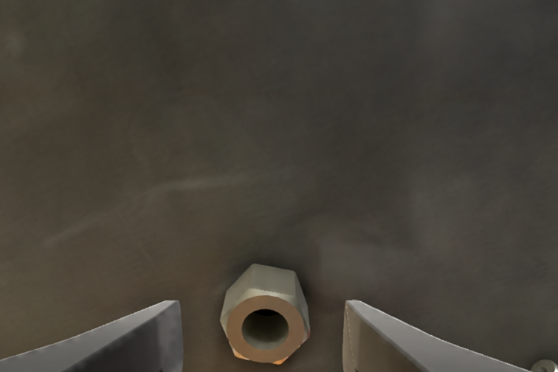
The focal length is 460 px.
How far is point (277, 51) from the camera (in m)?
0.09
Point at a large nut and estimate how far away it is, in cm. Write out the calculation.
Pixel: (256, 338)
Opposite edges: (258, 361), (276, 267)
Size in the image = √((276 − 258)² + (361 − 267)²) = 96 px
Physical size ≈ 2.1 cm
Distance from the camera = focal length × physical size ÷ size in the image = 460 × 2.1 ÷ 96 = 10.1 cm
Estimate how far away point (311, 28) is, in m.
0.09
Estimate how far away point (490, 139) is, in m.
0.10
